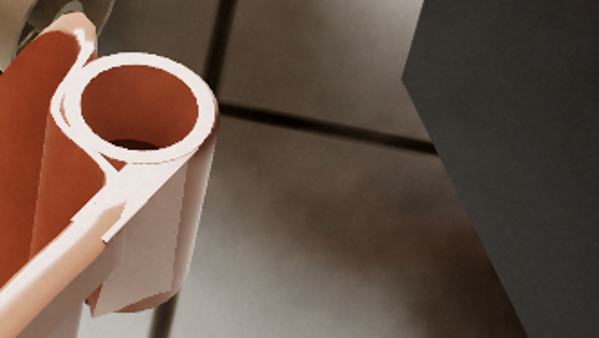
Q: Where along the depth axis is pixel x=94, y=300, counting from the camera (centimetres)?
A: Approximately 26.4cm.
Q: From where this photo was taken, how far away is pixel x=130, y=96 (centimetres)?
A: 27.0cm.
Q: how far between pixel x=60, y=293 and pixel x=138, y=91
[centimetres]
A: Approximately 4.9cm.
